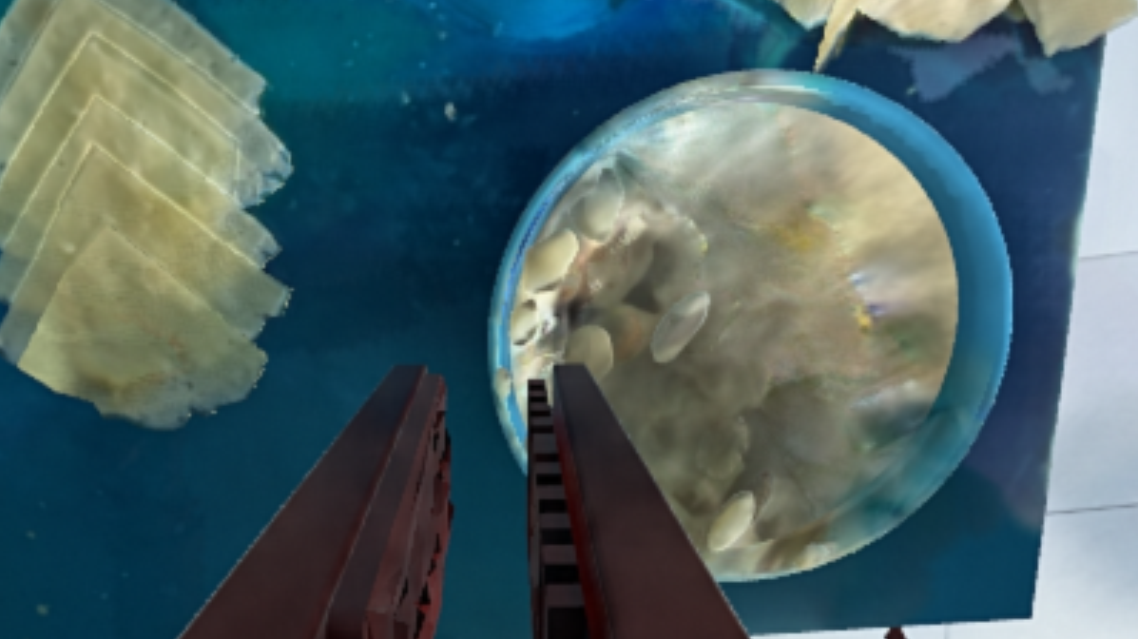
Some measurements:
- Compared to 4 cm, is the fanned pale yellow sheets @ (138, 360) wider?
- Yes.
